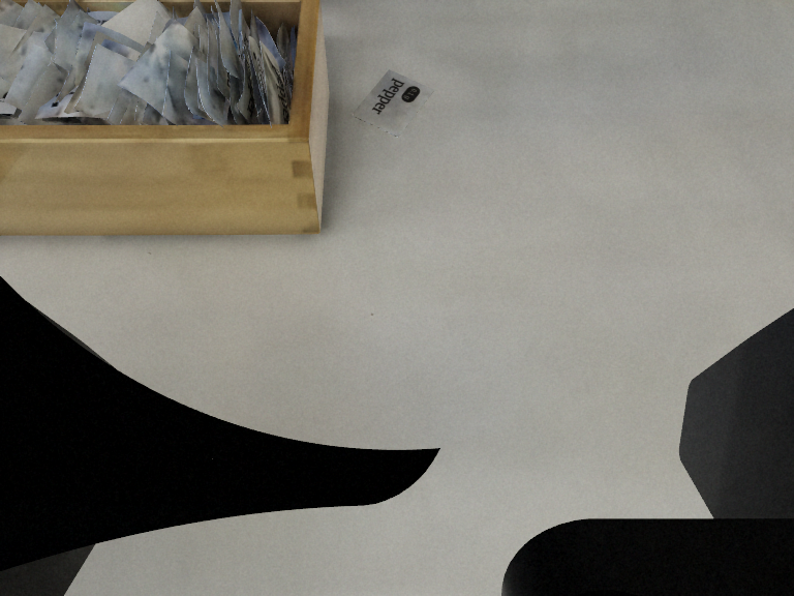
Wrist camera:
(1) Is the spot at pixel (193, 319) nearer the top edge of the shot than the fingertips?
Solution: Yes.
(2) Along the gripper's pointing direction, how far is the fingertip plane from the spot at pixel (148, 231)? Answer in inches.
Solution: For the fingertips to be even with the spot at pixel (148, 231), the arm must advance 9.9 inches.
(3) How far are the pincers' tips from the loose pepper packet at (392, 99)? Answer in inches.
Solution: The gap from the gripper tips to the loose pepper packet at (392, 99) is around 12.6 inches.
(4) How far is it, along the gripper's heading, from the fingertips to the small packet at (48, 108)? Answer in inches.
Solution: The gripper's remaining advance to be level with the small packet at (48, 108) is 9.3 inches.
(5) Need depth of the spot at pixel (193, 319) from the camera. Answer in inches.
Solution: The range from the camera to the spot at pixel (193, 319) is 13.5 inches.
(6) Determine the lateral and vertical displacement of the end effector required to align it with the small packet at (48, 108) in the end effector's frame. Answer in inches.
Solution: Lining the jaws up with the small packet at (48, 108) requires a translation of 5.5 inches to the left and 0.1 inches up.
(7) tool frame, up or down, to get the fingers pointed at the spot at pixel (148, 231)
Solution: For pointing at the spot at pixel (148, 231), the required vertical shift in the end effector's frame is down.
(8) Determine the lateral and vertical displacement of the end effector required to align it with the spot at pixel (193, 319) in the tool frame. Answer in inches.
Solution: The alignment correction needed for the spot at pixel (193, 319) in the gripper's own frame is 3.4 inches to the left and 3.2 inches down.
